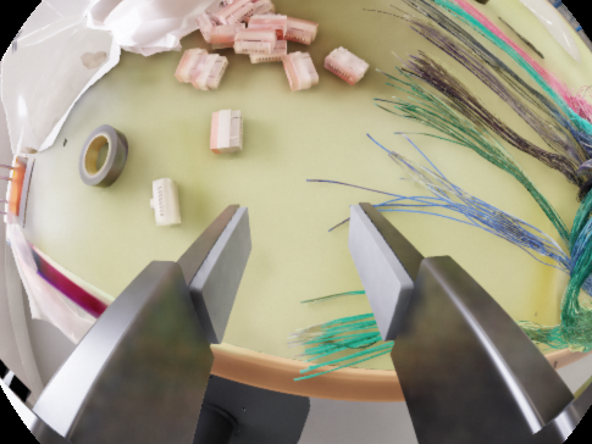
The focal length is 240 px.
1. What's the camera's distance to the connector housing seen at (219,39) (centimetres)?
around 15.7 centimetres
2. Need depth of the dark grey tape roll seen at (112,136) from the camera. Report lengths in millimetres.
around 155 millimetres
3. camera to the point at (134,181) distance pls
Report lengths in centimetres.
around 17.1 centimetres
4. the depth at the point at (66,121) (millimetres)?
around 176 millimetres
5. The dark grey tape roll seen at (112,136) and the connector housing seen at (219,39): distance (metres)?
around 0.126 metres
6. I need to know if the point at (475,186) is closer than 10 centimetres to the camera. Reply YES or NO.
NO
